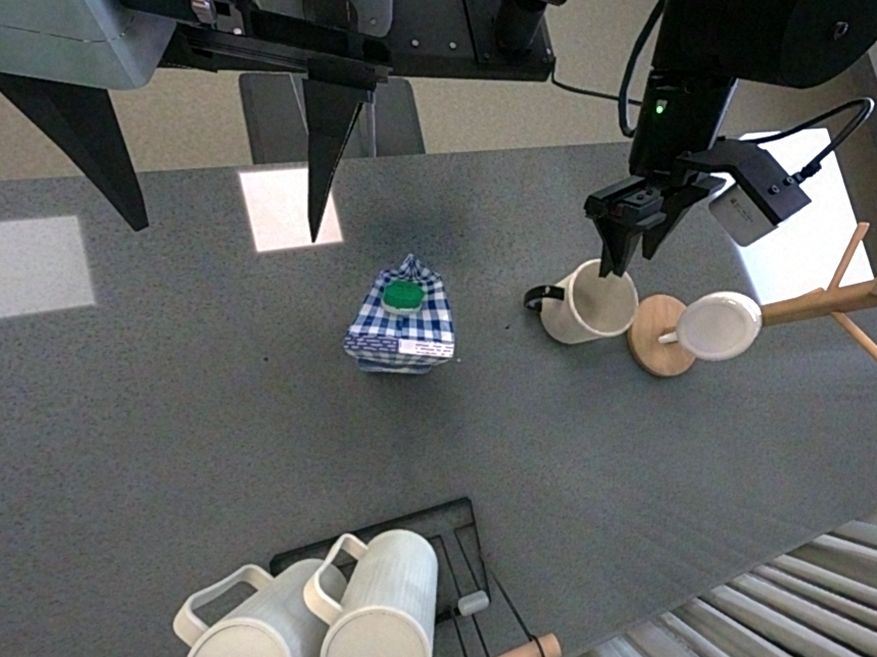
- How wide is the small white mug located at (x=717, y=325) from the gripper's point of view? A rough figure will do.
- 0.09 m.
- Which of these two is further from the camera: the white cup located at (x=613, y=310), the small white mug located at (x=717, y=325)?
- The white cup.
